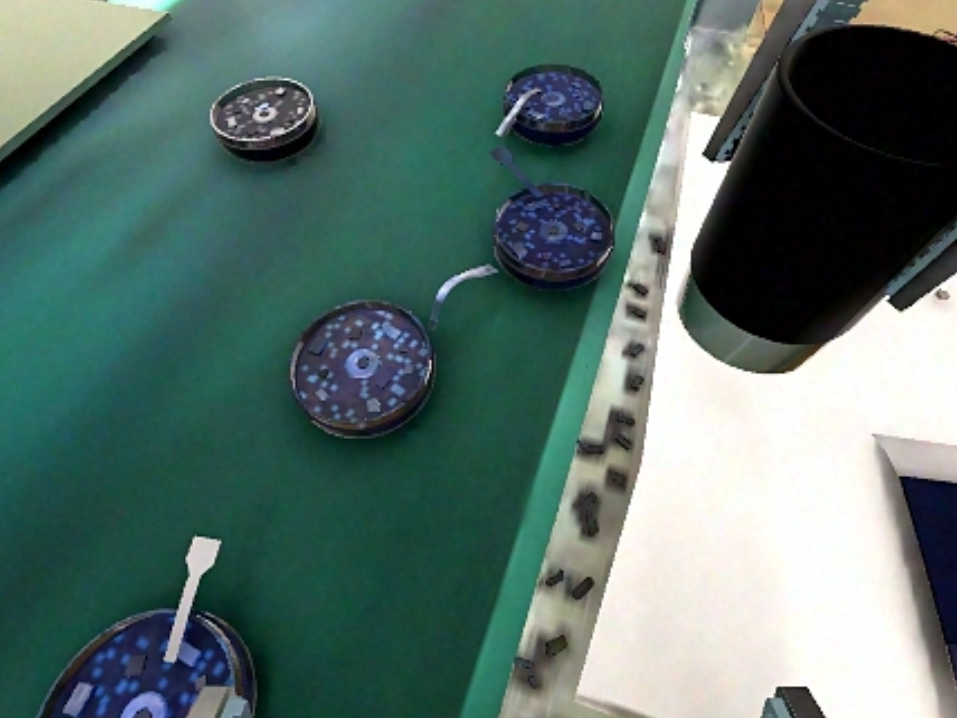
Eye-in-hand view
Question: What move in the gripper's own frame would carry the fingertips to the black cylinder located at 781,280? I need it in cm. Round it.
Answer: right 8 cm, up 5 cm, forward 8 cm

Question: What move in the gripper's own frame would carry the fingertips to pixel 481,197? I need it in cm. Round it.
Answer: left 1 cm, up 5 cm, forward 26 cm

